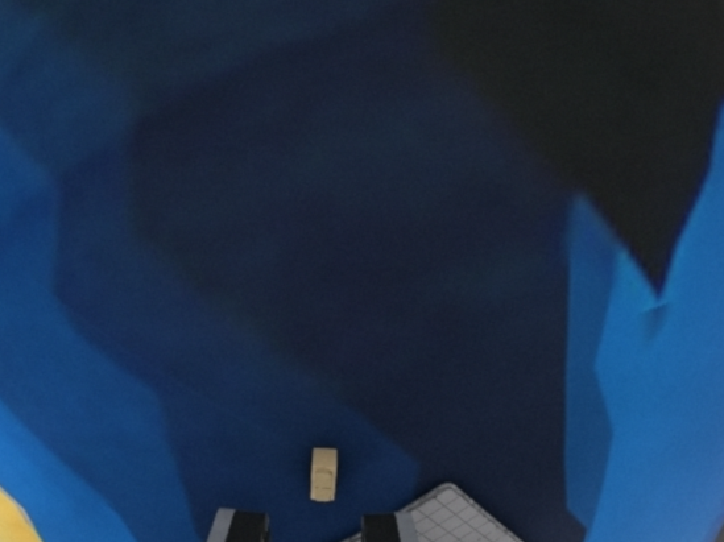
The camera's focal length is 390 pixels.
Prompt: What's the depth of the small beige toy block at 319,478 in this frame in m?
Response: 0.111 m

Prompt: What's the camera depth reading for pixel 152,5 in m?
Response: 0.088 m

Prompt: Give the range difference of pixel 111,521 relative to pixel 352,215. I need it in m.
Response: 0.023 m

